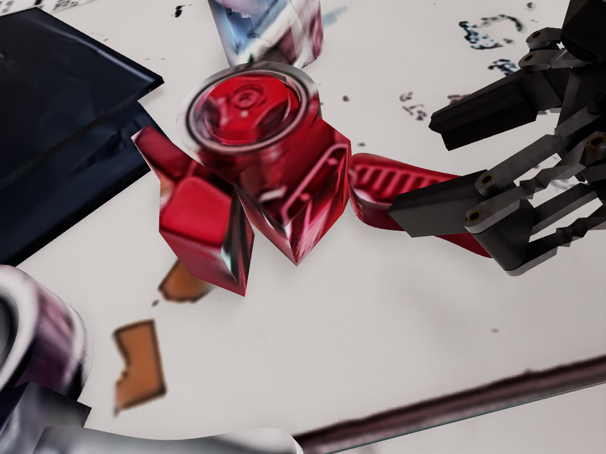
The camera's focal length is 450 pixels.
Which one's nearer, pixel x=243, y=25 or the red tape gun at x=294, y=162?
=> The red tape gun at x=294, y=162
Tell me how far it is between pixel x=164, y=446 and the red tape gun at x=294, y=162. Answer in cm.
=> Approx. 17.1 cm
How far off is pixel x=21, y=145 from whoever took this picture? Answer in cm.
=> Approx. 38.0 cm
